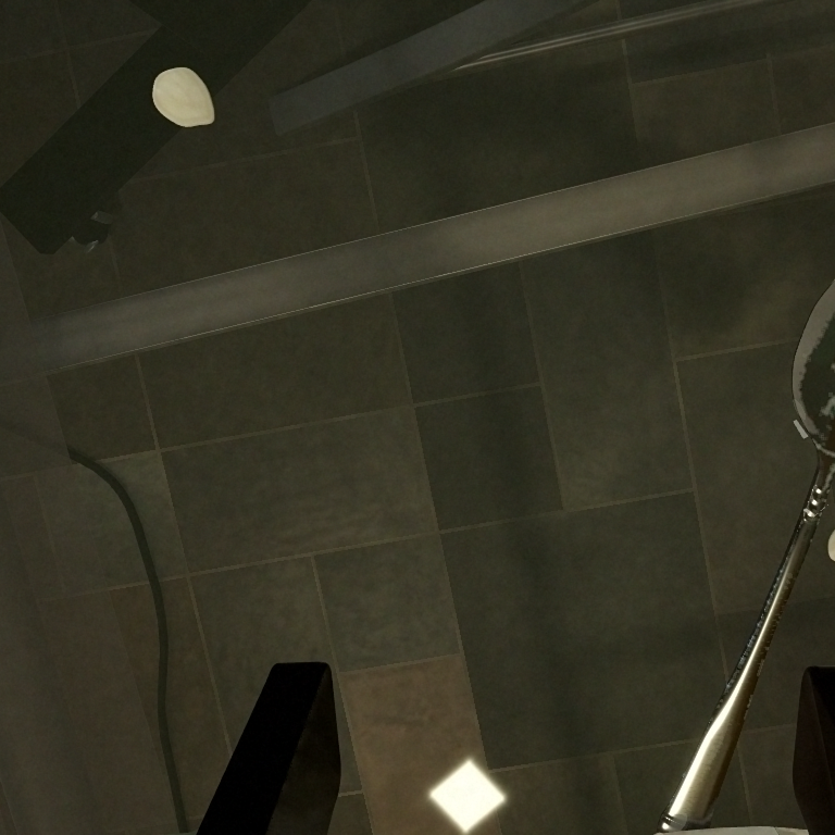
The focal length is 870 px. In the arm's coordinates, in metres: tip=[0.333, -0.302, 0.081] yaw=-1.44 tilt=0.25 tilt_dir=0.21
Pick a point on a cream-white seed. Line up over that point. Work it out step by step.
Cream-white seed: at (175, 103)
Spot straight below the gripper: (561, 489)
Error right in the image ≈ -0.108 m
Error up in the image ≈ 0.110 m
Image right, in the arm's axes = (cos(yaw), sin(yaw)) = (cos(-1.44), sin(-1.44)) = (0.130, -0.991)
Image up, in the arm's axes = (-sin(yaw), cos(yaw)) = (0.991, 0.130)
Move = error right × image right + error up × image up = -0.108 × (0.130, -0.991) + 0.110 × (0.991, 0.130) = (0.095, 0.121) m
Target = tip + move = (0.333, -0.302) + (0.095, 0.121) = (0.428, -0.181) m
Length of the move = √(0.095² + 0.121²) = 0.154 m
Lined up before the move (within 0.02 m)? 0.154 ≥ 0.02, so no
